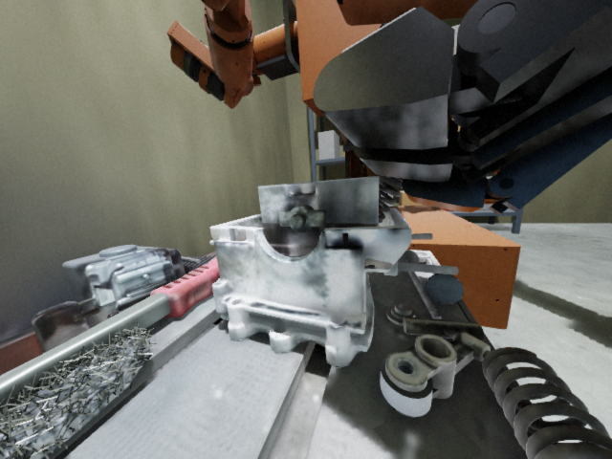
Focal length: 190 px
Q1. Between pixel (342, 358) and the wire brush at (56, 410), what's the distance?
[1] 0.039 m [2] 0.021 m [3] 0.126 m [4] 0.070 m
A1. 3

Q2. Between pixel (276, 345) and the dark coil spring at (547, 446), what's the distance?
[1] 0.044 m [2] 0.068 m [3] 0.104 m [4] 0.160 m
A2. 3

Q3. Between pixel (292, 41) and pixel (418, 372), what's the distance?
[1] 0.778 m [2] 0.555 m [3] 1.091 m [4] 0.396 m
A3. 1

